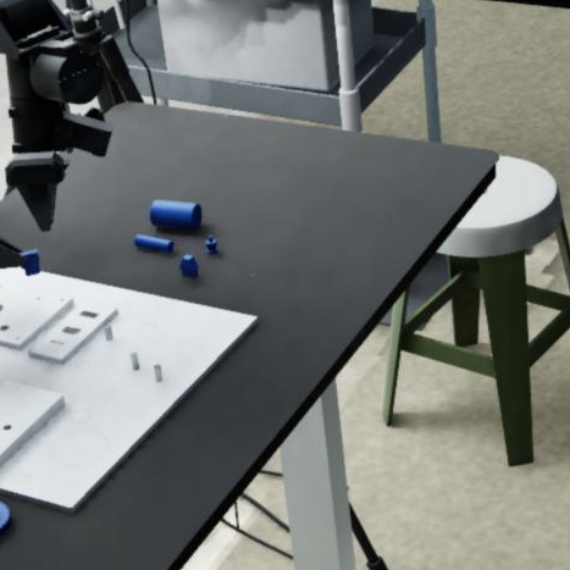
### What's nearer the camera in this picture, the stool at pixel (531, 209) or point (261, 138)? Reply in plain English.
Point (261, 138), it seems.

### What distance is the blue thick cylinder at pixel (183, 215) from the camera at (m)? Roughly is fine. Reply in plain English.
The blue thick cylinder at pixel (183, 215) sits about 2.4 meters away.

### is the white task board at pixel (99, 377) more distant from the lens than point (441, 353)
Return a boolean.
false

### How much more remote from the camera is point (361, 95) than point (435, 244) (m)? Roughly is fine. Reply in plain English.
My estimate is 1.4 meters.

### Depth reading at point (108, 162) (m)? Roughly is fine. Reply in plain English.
The depth is 2.6 meters.

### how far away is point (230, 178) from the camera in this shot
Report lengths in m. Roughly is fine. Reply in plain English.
2.5 meters or so.

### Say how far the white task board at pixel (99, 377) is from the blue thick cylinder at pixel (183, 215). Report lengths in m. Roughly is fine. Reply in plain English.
Estimated: 0.3 meters.

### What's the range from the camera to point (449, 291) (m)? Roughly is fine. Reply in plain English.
Its depth is about 3.5 meters.

